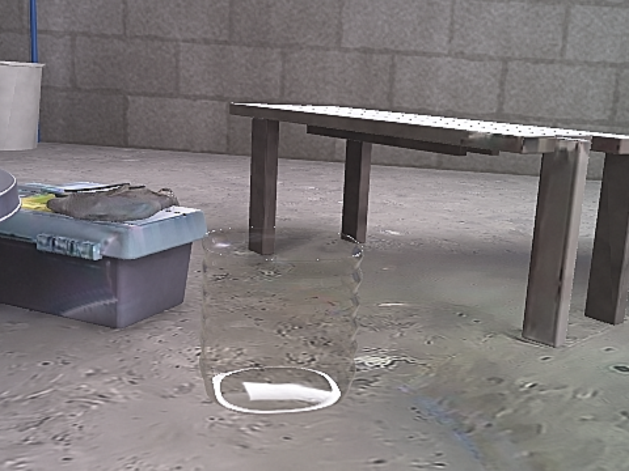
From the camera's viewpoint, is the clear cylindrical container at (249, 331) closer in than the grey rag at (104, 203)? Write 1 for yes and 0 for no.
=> 1
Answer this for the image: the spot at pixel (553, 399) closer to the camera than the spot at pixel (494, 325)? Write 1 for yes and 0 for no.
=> 1
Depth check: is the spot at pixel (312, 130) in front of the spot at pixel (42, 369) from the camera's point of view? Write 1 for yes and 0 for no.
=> 0
